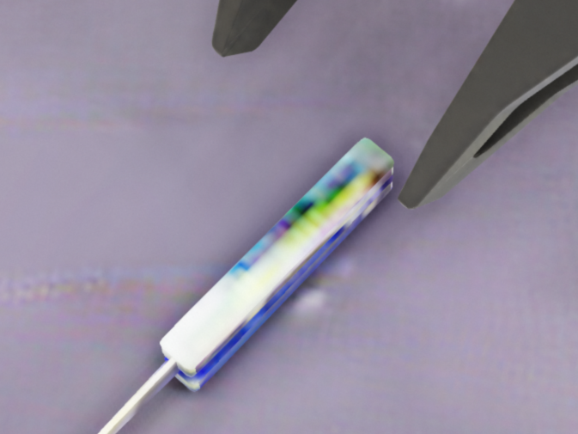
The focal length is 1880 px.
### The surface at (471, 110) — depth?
334 millimeters

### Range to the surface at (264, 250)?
379 millimeters

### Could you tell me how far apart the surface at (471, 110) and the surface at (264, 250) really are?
64 millimeters

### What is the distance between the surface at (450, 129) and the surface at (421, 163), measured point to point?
11 millimeters

